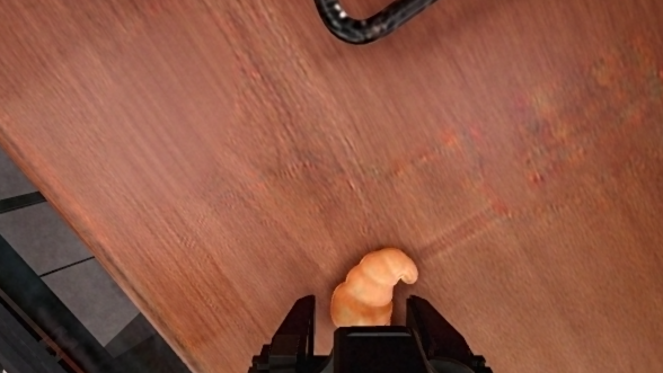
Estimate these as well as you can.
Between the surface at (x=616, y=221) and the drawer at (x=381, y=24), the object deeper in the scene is the surface at (x=616, y=221).
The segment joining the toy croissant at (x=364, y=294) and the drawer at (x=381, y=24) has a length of 127 mm.
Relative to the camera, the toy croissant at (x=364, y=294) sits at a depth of 159 mm.
